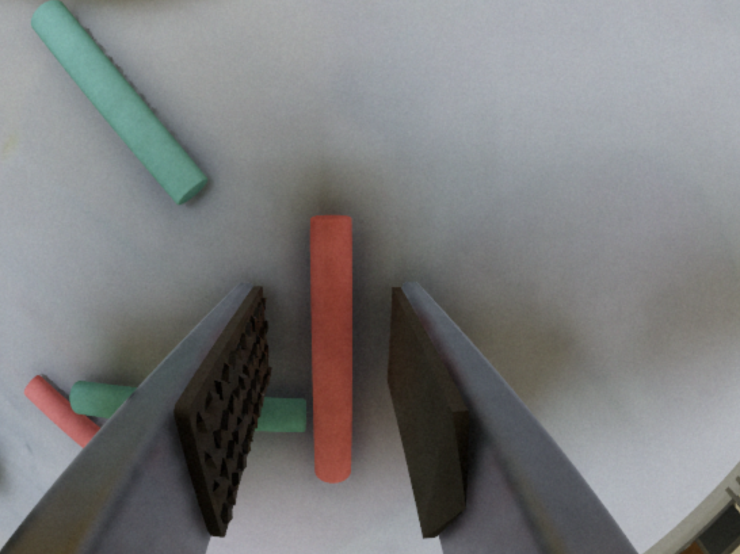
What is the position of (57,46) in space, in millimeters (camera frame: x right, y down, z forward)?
(-73, -60, 59)

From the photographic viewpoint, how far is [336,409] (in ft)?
0.30

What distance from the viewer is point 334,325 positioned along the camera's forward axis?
0.277 feet

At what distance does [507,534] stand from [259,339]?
61 mm

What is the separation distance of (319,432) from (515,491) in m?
0.07

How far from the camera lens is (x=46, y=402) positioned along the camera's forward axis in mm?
85

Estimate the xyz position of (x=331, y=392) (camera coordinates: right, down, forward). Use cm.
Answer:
(-0.9, 2.8, 8.9)

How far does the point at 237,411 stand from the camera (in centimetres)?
5.8

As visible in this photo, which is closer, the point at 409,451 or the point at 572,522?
the point at 572,522

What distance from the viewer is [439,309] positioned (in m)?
0.07

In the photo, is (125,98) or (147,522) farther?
(125,98)

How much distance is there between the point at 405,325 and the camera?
0.07 meters

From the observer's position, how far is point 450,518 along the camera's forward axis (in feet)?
0.13

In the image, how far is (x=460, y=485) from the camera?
38 mm

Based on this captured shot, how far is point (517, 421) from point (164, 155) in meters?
0.08

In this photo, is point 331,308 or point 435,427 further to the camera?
point 331,308
